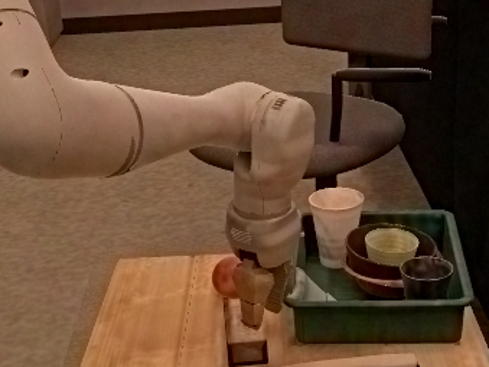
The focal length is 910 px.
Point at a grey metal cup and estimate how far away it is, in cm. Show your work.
Location: (423, 276)
Edge pixels: (402, 278), (451, 278)
Apparent size = 451 - 402 = 49 px
Physical size ~ 7.0 cm
Depth = focal length * physical size / apparent size = 910 * 7.0 / 49 = 130.0 cm
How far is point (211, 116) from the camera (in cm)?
98.6
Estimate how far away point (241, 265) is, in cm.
117.1
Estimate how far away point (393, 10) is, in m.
2.057
